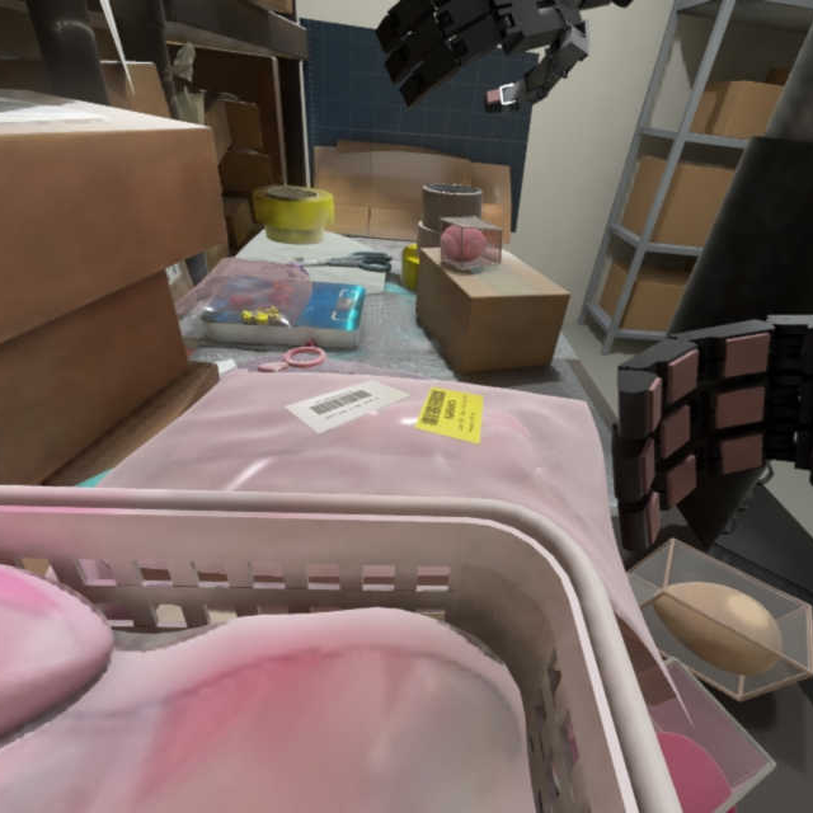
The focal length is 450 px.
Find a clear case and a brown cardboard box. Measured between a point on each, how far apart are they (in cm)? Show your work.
Clear case: pixel (464, 244), depth ≈ 46.6 cm
Brown cardboard box: pixel (493, 309), depth ≈ 43.8 cm
Gap in the image plane ≈ 7.9 cm
Depth gap = 46.6 − 43.8 = 2.8 cm
Total distance = √(gap in the image plane² + depth gap²) = √(7.9² + 2.8²) = 8.4 cm
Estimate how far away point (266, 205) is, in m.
0.684
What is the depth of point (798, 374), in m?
0.277
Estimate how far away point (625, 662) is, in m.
0.071
